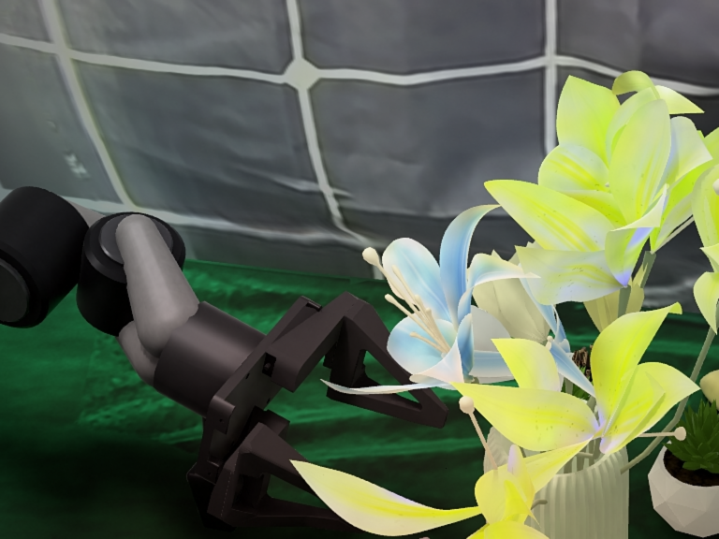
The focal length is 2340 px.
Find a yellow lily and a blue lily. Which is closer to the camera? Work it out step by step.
Yellow lily: at (346, 499), depth: about 109.1 cm
Blue lily: at (411, 268), depth: about 120.0 cm
Comparison: 109.1 < 120.0
Closer: yellow lily
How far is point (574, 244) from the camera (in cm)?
116.2
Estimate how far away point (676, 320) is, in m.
1.54
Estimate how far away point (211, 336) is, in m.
1.28
